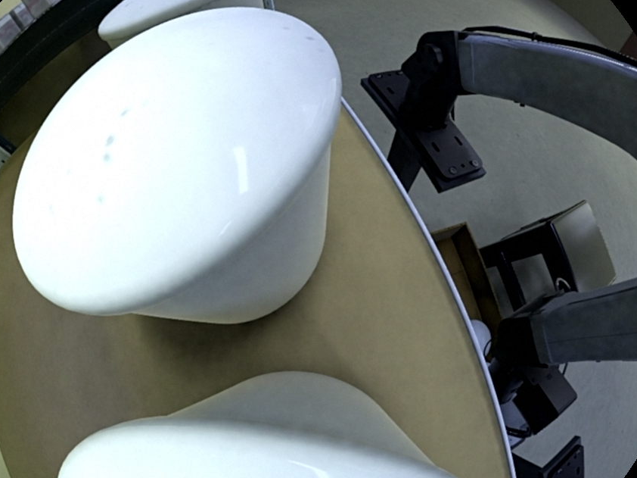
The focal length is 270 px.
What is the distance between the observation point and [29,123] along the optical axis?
0.240m

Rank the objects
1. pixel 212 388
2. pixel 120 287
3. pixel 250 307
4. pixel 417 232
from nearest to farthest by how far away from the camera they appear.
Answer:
1. pixel 120 287
2. pixel 250 307
3. pixel 212 388
4. pixel 417 232

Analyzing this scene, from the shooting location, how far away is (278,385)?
0.211ft

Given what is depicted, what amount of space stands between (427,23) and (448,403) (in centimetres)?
164.2

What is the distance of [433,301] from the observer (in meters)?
0.110

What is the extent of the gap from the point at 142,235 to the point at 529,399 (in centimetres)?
36.0

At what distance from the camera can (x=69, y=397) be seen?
0.090 meters

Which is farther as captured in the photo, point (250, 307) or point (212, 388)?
point (212, 388)

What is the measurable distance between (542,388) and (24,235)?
37.2cm

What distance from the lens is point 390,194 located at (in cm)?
12.8

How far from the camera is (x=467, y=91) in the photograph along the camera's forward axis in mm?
198

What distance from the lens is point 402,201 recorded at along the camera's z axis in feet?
0.414

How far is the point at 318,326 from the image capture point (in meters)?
0.107

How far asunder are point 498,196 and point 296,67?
843 millimetres

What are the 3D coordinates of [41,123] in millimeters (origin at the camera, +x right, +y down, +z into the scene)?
(-503, -221, 272)

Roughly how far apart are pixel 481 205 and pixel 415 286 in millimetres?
707

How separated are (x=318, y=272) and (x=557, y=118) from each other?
145.0 cm

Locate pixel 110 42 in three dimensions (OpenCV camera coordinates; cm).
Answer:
(-10.0, -9.8, 7.9)

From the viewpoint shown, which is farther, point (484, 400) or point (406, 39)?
point (406, 39)

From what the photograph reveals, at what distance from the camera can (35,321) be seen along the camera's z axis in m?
0.104

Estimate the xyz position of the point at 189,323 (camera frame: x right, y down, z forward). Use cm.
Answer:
(-5.8, 3.8, 10.8)

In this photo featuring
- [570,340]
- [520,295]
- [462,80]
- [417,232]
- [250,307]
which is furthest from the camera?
[520,295]
